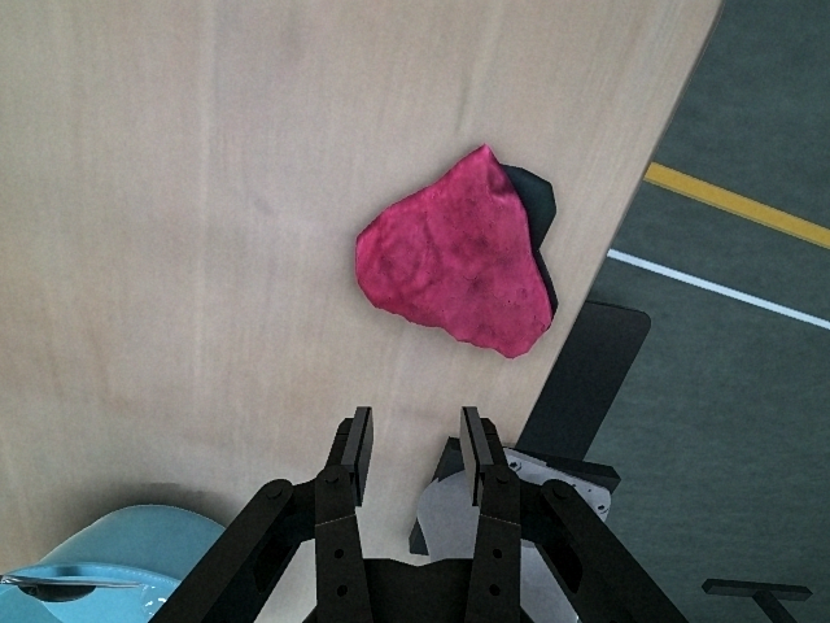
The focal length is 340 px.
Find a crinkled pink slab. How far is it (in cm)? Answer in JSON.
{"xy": [472, 225], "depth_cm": 25.7}
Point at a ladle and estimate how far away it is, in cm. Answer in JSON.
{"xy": [43, 593], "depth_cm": 26.3}
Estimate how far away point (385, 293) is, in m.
0.272
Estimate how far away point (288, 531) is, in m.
0.112
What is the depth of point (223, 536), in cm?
9.9
